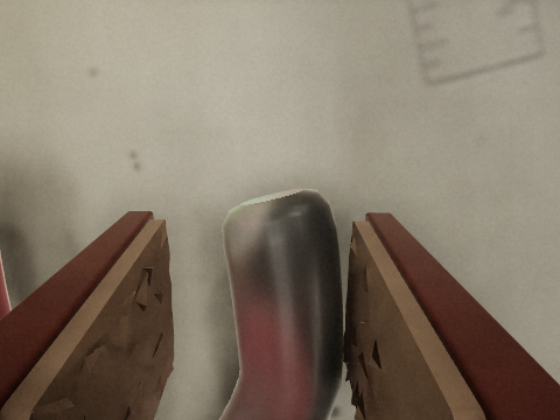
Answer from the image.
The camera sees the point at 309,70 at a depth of 3.4 inches.
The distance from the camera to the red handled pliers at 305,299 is 2.4 inches.
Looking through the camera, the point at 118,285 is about 1.8 inches away.
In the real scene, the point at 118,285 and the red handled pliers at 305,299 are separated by 1.0 inches, point to point.
